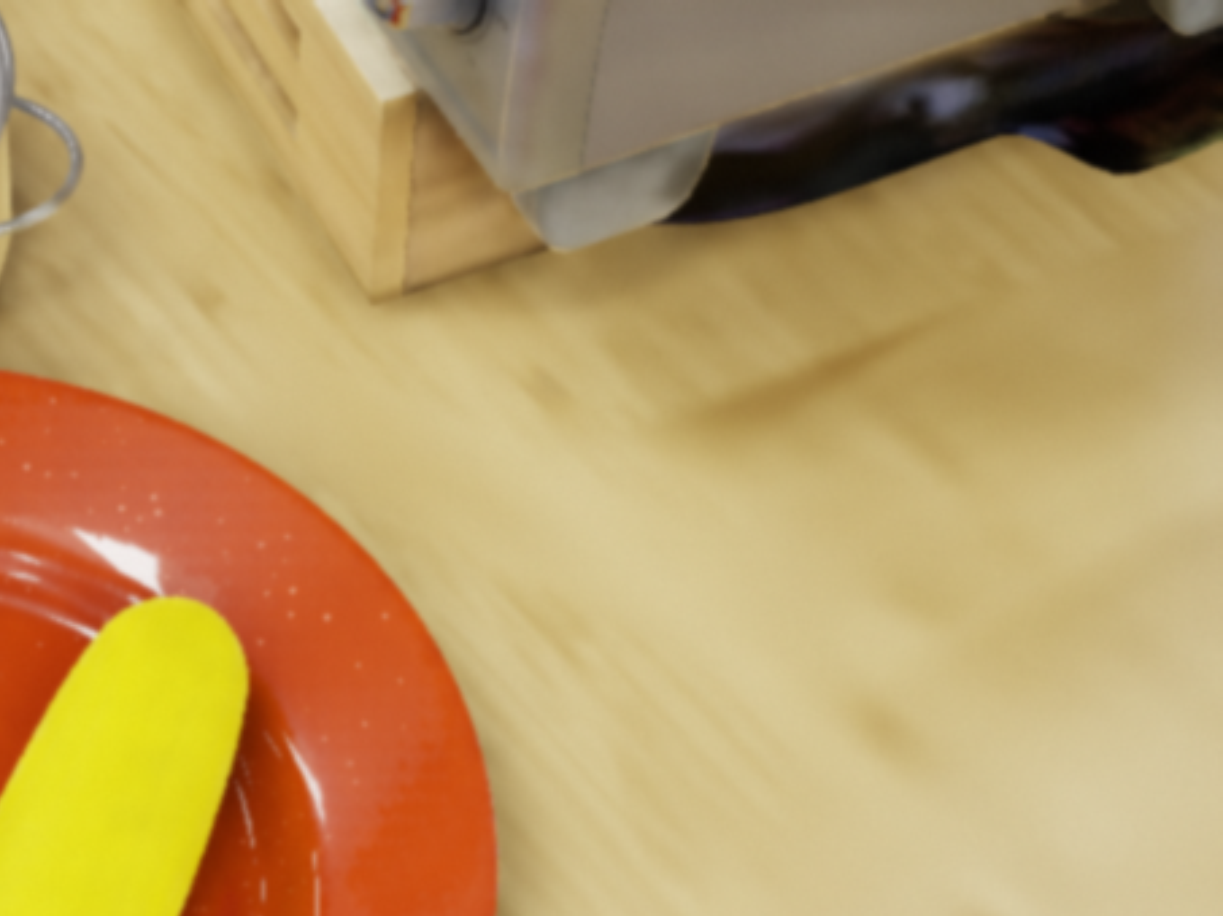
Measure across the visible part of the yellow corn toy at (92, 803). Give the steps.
Actual size ≈ 4.1 cm
Endpoints: (16, 767), (202, 855)
Size in pixels = sqrt((202 - 16)^2 + (855 - 767)^2) = 206 px
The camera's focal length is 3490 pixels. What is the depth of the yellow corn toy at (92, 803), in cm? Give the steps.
Distance from the camera = focal length * actual size / size in pixels = 3490 * 4.1 / 206 = 69.5 cm
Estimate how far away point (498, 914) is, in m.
0.716
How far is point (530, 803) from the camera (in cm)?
73.4
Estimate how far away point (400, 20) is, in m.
0.723
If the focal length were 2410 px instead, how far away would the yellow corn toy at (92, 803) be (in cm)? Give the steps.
Distance from the camera = focal length * actual size / size in pixels = 2410 * 4.1 / 206 = 48.0 cm
